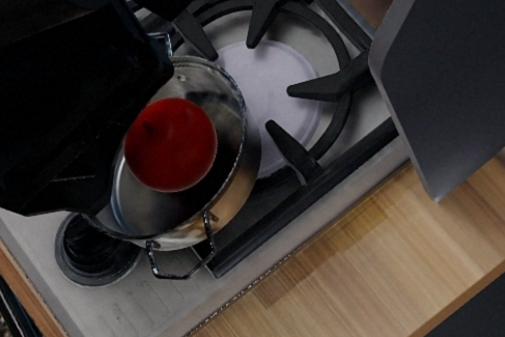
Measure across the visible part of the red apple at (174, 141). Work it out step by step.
True size ≈ 4.6 cm
Endpoints: (146, 185), (199, 105)
Size in the image = √((199 - 146)² + (185 - 105)²) = 96 px
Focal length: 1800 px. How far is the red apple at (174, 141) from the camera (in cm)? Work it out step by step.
Distance = focal length · true size / size in the image = 1800 · 4.6 / 96 = 86.2 cm
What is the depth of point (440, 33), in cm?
77.5
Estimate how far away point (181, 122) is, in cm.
86.1
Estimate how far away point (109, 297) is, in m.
0.902
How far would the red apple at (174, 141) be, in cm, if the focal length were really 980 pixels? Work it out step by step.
Distance = focal length · true size / size in the image = 980 · 4.6 / 96 = 47.0 cm
